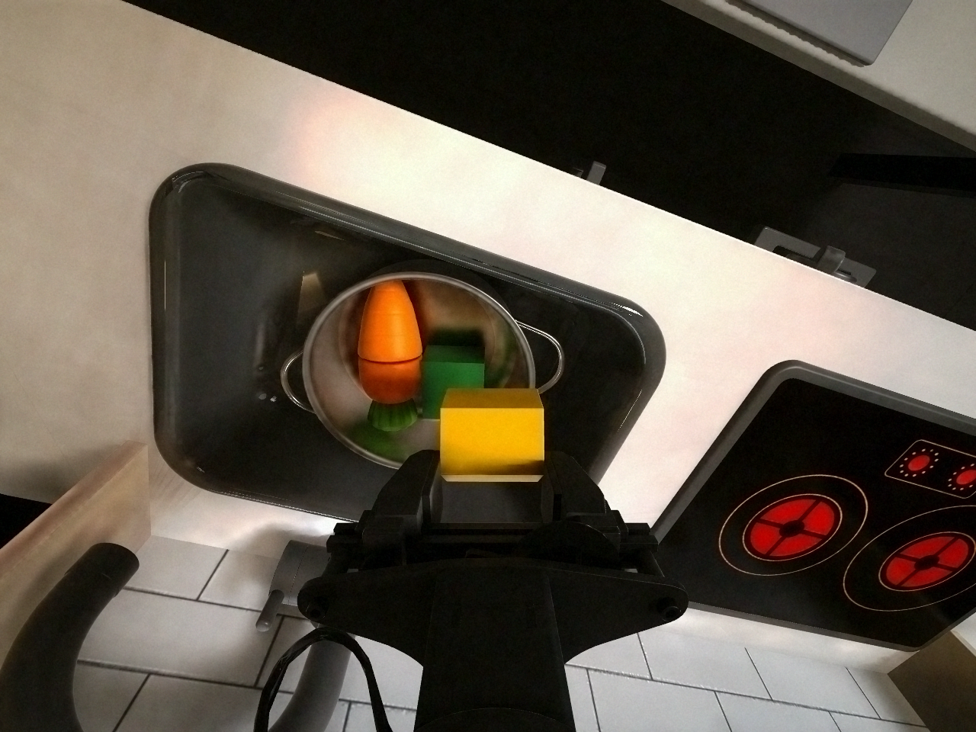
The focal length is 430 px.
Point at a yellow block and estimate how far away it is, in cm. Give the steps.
Location: (510, 451)
Endpoints: (440, 435), (543, 435)
Apparent size = 543 - 440 = 103 px
Actual size ≈ 3.9 cm
Distance = focal length · actual size / apparent size = 430 · 3.9 / 103 = 16.3 cm
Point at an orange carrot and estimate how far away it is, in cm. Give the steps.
Location: (385, 314)
Endpoints: (360, 329), (415, 318)
Apparent size = √((415 - 360)² + (329 - 318)²) = 56 px
Actual size ≈ 3.1 cm
Distance = focal length · actual size / apparent size = 430 · 3.1 / 56 = 23.8 cm
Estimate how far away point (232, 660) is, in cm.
22.4
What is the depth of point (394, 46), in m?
0.60
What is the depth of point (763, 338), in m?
0.21
